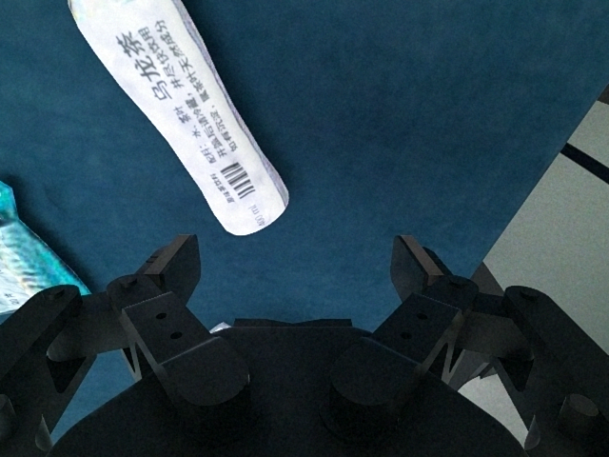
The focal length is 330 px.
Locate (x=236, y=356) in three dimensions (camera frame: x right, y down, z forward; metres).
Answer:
(-0.013, 0.024, 0.063)

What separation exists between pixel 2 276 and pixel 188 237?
304 mm

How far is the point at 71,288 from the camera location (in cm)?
9.8

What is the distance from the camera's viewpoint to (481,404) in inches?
20.03

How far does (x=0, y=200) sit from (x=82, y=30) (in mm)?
186

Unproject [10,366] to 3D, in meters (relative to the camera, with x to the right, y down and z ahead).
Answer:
(-0.062, 0.029, 0.070)

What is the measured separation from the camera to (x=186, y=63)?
8.10 inches

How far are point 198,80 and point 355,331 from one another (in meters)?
0.195

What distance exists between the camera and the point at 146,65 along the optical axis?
197 mm

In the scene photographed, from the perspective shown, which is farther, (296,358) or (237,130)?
(237,130)

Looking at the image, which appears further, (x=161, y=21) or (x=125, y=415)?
(x=161, y=21)

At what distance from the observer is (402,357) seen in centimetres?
6.4

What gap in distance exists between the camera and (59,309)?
0.291 feet

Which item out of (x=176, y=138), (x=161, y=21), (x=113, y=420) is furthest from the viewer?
(x=176, y=138)

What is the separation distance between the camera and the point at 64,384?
0.090 m

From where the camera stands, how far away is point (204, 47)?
220 millimetres

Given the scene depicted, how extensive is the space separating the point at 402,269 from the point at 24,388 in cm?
11.8
